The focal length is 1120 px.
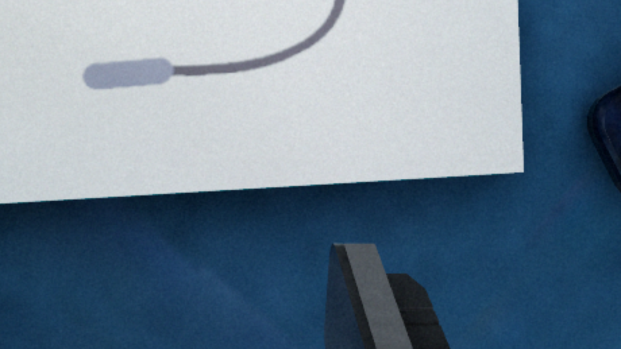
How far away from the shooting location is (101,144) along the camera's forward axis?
25.7 centimetres

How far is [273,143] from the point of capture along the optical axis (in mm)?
261

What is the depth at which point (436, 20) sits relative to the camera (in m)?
0.267

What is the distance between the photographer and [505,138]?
0.268 m

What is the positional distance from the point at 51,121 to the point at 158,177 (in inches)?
1.10

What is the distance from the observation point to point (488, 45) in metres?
0.268

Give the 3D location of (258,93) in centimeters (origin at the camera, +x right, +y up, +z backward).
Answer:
(-1.2, 1.9, -26.1)

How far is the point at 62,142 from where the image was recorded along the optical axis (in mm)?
256

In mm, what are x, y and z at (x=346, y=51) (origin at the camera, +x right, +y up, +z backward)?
(8, 29, -264)

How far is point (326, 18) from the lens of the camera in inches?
10.38

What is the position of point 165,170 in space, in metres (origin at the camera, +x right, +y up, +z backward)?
(-0.034, 0.001, -0.258)

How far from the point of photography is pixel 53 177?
0.255 metres

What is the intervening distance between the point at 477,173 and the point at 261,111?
0.052m

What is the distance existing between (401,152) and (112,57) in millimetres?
71

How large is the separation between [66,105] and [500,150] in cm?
10.1

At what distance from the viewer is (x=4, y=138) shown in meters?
0.254
